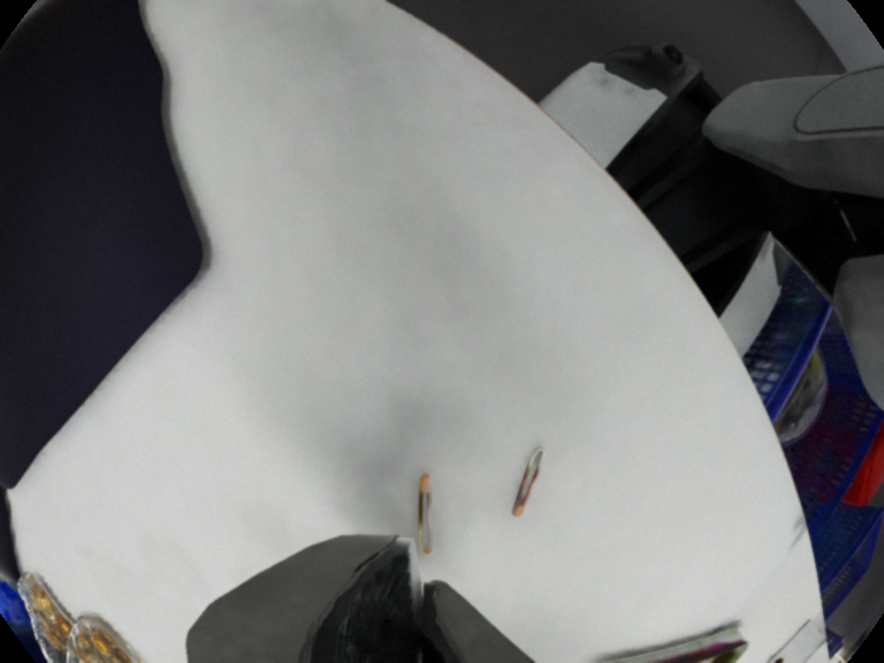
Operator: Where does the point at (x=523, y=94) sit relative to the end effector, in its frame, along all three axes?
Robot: right by 27 mm, up by 121 mm, forward by 29 mm
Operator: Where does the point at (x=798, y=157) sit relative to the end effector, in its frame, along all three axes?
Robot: right by 250 mm, up by 169 mm, forward by 90 mm
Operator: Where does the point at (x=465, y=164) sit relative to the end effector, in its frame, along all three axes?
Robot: right by 10 mm, up by 98 mm, forward by 29 mm
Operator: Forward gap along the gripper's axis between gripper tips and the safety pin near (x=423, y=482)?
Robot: around 26 mm
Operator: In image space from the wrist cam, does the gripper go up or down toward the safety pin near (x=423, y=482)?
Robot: up
